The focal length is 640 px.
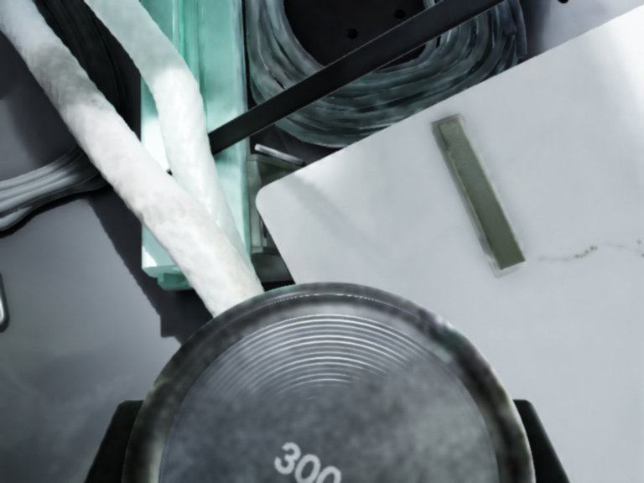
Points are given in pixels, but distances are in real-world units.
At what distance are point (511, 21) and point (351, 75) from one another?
0.124 meters

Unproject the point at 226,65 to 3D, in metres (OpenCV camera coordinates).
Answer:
(-0.038, -0.070, 0.253)

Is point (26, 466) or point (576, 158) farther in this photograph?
point (26, 466)

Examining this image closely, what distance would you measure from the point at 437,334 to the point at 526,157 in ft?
0.529

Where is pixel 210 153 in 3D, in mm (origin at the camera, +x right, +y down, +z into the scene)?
(-40, -31, 228)

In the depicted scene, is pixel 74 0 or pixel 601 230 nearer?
pixel 601 230

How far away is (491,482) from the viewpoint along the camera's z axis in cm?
8.6

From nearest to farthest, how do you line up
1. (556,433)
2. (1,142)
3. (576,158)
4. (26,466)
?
1. (556,433)
2. (576,158)
3. (26,466)
4. (1,142)

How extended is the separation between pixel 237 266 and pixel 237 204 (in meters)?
0.039

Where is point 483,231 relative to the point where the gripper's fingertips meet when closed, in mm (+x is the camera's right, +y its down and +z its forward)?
(56, -36, 109)

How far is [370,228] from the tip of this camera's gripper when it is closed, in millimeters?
117

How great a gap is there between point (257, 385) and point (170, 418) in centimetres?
1.3

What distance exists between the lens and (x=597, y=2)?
30.9cm

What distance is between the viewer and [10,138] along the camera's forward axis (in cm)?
29.7

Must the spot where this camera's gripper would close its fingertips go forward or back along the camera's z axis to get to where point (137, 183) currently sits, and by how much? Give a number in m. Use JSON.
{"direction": "forward", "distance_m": 0.097}

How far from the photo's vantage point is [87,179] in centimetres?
28.2

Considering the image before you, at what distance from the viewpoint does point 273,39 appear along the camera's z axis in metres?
0.284

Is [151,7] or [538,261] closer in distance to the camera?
[538,261]

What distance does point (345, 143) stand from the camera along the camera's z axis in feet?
0.910

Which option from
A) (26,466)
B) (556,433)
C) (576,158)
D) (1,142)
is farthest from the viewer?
(1,142)

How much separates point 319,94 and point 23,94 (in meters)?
0.176

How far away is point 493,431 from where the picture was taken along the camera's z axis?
0.288ft

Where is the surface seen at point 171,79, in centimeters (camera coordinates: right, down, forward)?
(-5.4, -5.8, 22.9)

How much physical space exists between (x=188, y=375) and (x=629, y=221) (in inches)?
7.56

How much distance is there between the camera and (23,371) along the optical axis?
26.8 cm

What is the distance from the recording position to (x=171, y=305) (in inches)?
10.89

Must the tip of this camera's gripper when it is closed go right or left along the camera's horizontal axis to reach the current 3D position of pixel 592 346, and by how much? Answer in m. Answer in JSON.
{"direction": "right", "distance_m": 0.092}
